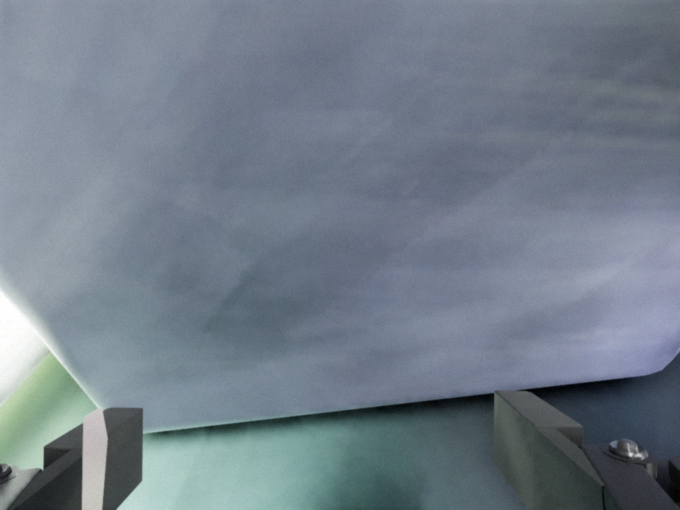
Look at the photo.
Input: With 1.2 in more along my pointing direction, would I still be short of the point at (147, 384)?
[a] No
[b] Yes
Output: a
Input: Need to align with the point at (507, 326): what's my horizontal and vertical correction?
[a] 1.7 in right and 0.8 in up
[b] 1.7 in left and 0.8 in up
[c] 1.7 in right and 0.8 in down
[d] 1.7 in left and 0.8 in down
Output: a
Input: Is the point at (362, 331) within 0.41 in of the gripper's line of approach?
[a] No
[b] Yes
Output: a
Input: In the tool frame, what's the up-or-down component of the offset to the point at (147, 384) from the tool axis?
Output: 0.2 in up
Input: Robot, how far forward along the approach axis is the point at (362, 331) from your fingertips?
[a] 1.7 in
[b] 0.4 in
[c] 3.7 in
[d] 0.8 in
Output: b
Input: For alignment with the point at (147, 384), what lateral step should the arm take?
[a] 1.7 in right
[b] 1.7 in left
Output: b
